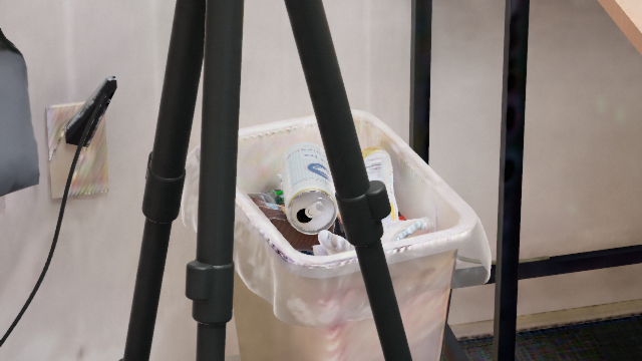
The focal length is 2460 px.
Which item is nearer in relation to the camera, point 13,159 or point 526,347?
point 13,159

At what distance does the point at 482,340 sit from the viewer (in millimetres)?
3153

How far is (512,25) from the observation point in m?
2.535

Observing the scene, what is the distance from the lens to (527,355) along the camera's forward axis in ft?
10.242

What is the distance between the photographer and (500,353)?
8.943 ft

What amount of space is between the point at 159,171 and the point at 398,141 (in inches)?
31.77

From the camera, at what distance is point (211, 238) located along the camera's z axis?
1.894m

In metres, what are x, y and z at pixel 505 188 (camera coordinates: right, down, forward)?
(0.197, 0.008, 2.626)

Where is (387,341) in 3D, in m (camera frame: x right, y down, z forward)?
(0.057, 0.137, 2.084)

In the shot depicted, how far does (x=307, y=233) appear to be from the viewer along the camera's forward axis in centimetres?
265.6

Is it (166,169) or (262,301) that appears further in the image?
(262,301)

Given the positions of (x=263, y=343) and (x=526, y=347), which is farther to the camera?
(x=526, y=347)

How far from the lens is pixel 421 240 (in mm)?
2611

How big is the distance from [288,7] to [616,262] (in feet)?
4.251

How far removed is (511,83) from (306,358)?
37.8 cm

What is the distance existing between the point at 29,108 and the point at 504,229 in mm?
528

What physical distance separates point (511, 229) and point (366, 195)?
26.42 inches

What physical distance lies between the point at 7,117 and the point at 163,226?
469 mm

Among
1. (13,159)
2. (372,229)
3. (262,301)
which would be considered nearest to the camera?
(372,229)

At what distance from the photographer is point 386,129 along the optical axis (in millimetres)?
2835

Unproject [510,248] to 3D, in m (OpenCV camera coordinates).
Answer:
(0.205, 0.073, 2.664)

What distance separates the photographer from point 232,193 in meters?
1.891

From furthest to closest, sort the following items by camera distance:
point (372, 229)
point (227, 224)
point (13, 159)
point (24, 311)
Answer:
point (24, 311)
point (13, 159)
point (372, 229)
point (227, 224)
